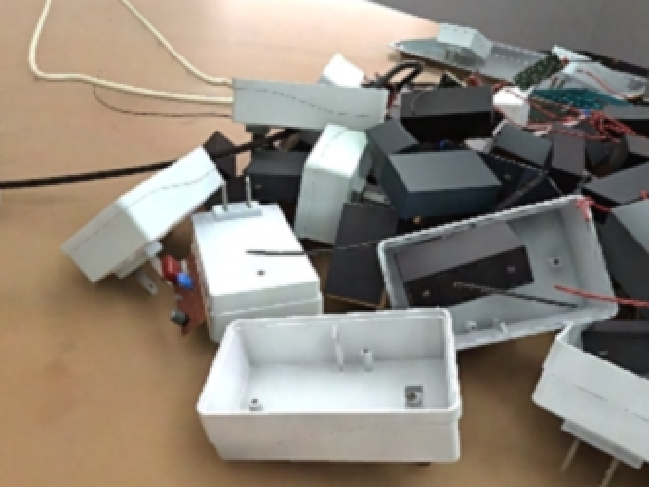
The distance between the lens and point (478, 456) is 23 centimetres.
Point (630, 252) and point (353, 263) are 11 centimetres apart.
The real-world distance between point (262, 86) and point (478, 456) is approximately 21 centimetres.
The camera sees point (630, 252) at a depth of 24 centimetres.
